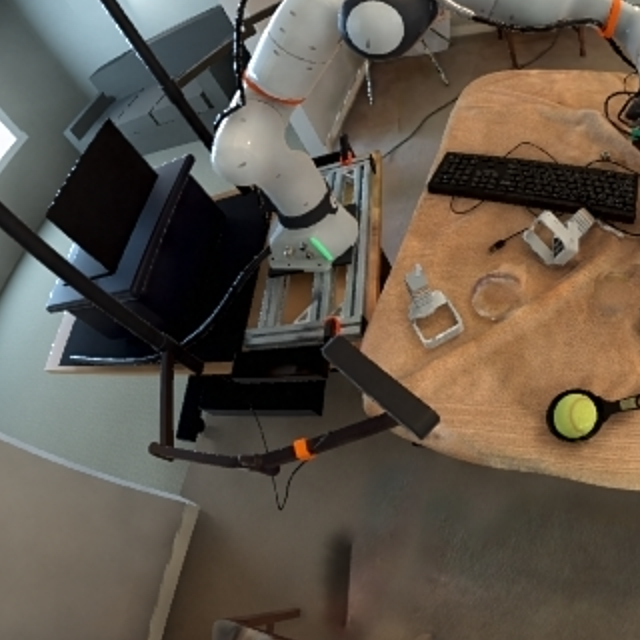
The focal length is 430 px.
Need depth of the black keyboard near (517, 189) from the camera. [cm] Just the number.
77.8
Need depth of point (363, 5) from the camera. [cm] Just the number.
38.4
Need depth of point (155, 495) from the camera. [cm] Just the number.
148.5
